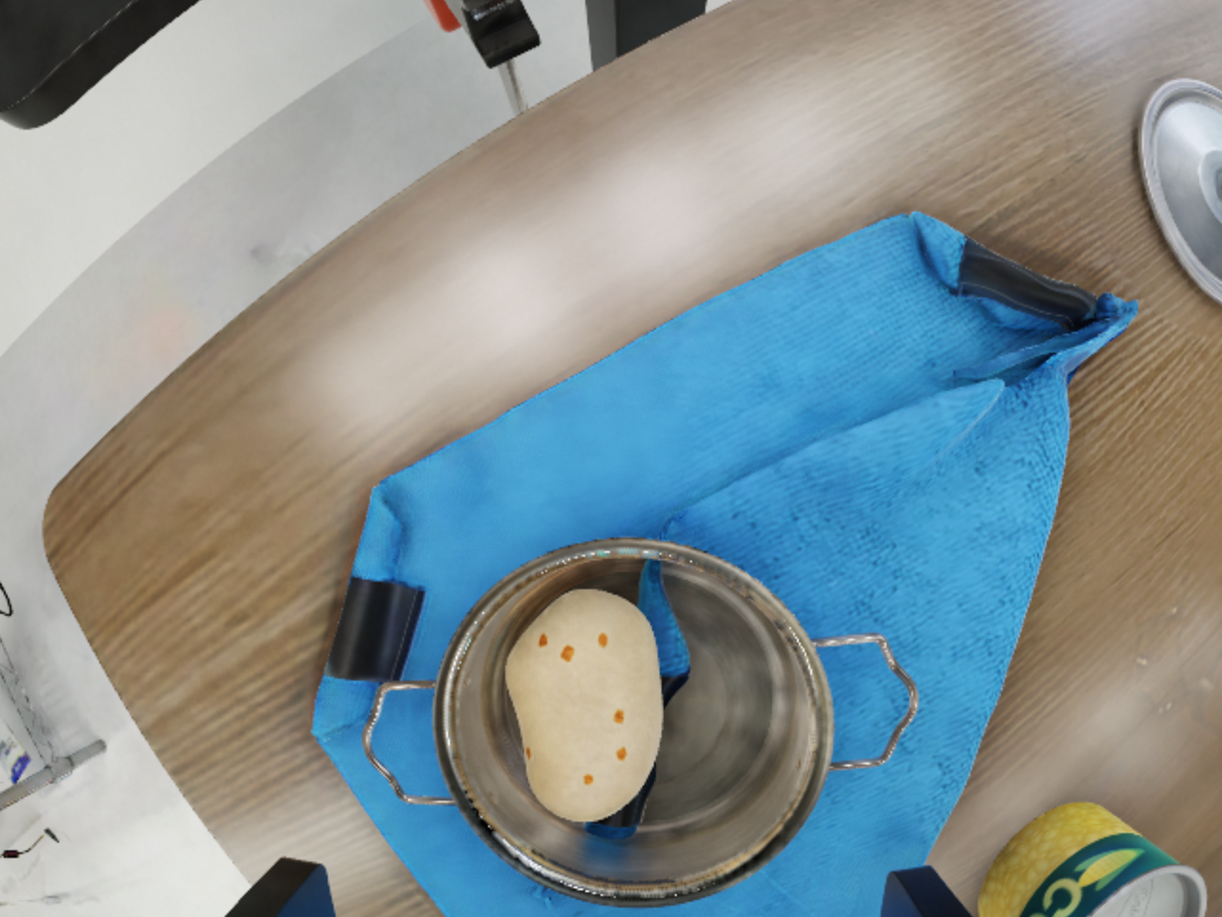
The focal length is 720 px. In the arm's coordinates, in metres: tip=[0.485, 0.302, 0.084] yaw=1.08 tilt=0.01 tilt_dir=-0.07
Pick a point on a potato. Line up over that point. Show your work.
Potato: pixel (565, 677)
Spot straight below the gripper: (614, 748)
Error right in the image: about -0.011 m
Error up in the image: about 0.018 m
Image right, in the arm's axes = (cos(yaw), sin(yaw)) = (cos(1.08), sin(1.08)) = (0.471, 0.882)
Image up, in the arm's axes = (-sin(yaw), cos(yaw)) = (-0.882, 0.471)
Move = error right * image right + error up * image up = -0.011 * (0.471, 0.882) + 0.018 * (-0.882, 0.471) = (-0.021, -0.001) m
Goal = tip + move = (0.485, 0.302) + (-0.021, -0.001) = (0.464, 0.301) m
Distance to move = sqrt((-0.021)^2 + (-0.001)^2) = 0.021 m
Already lined up (within 0.02 m)? 0.021 >= 0.02, so no
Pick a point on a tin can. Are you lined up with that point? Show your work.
Tin can: pixel (1051, 866)
Spot straight below the gripper: (614, 748)
Error right in the image: about 0.139 m
Error up in the image: about -0.062 m
Image right, in the arm's axes = (cos(yaw), sin(yaw)) = (cos(1.08), sin(1.08)) = (0.471, 0.882)
Image up, in the arm's axes = (-sin(yaw), cos(yaw)) = (-0.882, 0.471)
Move = error right * image right + error up * image up = 0.139 * (0.471, 0.882) + (-0.062) * (-0.882, 0.471) = (0.120, 0.093) m
Goal = tip + move = (0.485, 0.302) + (0.120, 0.093) = (0.605, 0.395) m
Distance to move = sqrt(0.120^2 + 0.093^2) = 0.152 m
Lined up (within 0.02 m)? 0.152 >= 0.02, so no
